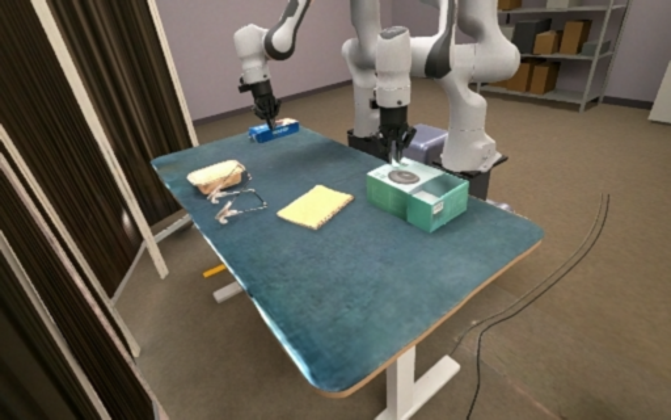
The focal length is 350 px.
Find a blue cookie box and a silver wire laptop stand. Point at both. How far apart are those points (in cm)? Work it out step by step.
Blue cookie box: pixel (290, 126), depth ≈ 168.4 cm
Silver wire laptop stand: pixel (224, 210), depth ≈ 104.3 cm
Offset in the image plane ≈ 41.2 cm
Depth offset = 168.4 − 104.3 = 64.1 cm
Straight-line distance = √(offset in the image plane² + depth offset²) = √(41.2² + 64.1²) = 76.2 cm
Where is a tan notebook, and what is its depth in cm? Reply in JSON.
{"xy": [315, 217], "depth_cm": 103.4}
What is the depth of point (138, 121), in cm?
176.2
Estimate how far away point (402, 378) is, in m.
1.106
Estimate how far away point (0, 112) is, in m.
1.077
